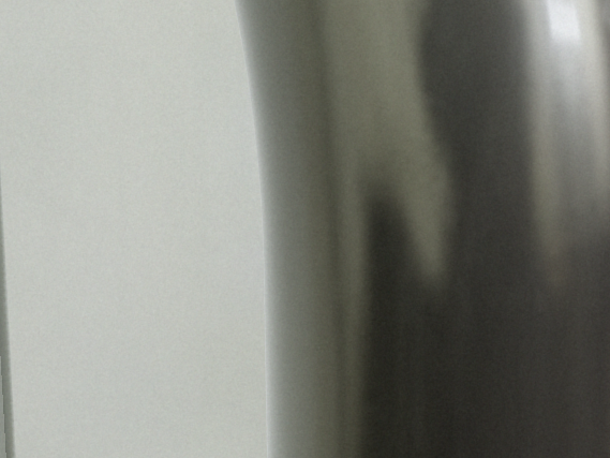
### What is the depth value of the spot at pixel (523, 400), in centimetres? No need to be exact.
Estimated at 6 centimetres.

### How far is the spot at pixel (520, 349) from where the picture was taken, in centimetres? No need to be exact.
Looks like 6 centimetres.

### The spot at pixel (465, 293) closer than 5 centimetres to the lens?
No

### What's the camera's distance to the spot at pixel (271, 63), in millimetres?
That's 64 millimetres.

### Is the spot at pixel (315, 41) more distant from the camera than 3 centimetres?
Yes

